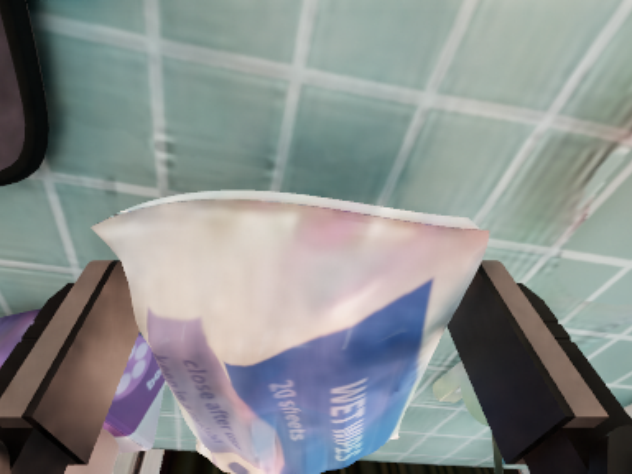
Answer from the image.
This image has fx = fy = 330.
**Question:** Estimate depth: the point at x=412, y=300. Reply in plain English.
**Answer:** It's roughly 71 mm from the lens.

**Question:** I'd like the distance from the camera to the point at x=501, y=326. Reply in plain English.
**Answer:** Looks like 70 mm.

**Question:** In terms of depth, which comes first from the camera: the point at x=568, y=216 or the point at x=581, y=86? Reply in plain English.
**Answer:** That would be the point at x=581, y=86.

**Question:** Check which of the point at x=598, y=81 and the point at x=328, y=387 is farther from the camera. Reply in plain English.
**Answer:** The more distant is the point at x=598, y=81.

